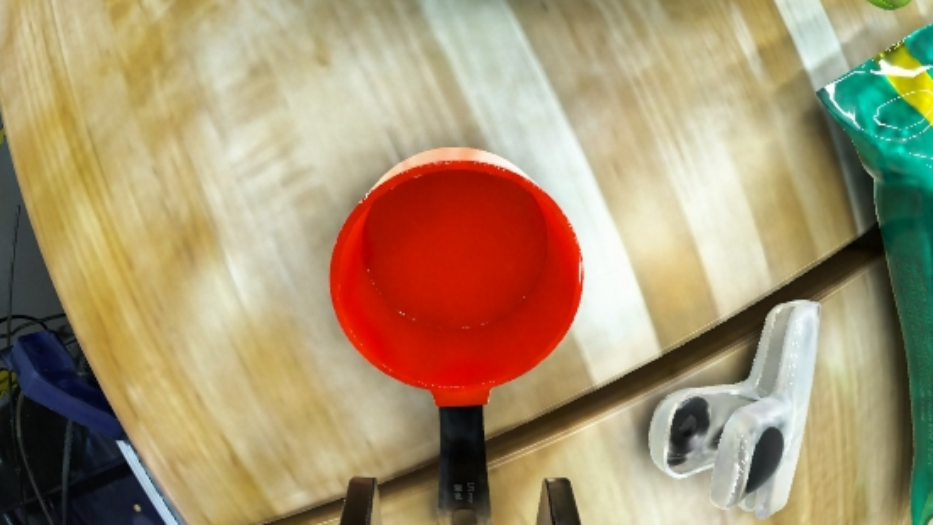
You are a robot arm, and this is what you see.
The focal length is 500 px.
How far are you from the red measuring cup at (444, 254)? Measure from the fingertips. (Unit: cm) A rough figure will do. Around 7 cm
Gripper vs the spot at (456, 364) in the camera picture: move up or move down to point straight at it? Up
In gripper coordinates, how is the spot at (476, 437) offset from the fingertips? (Unit: cm) A rough figure will do. 1 cm to the right / 1 cm up / 2 cm forward
How far back from the lens is the spot at (456, 364)? (Unit: cm) A rough figure will do. Around 14 cm
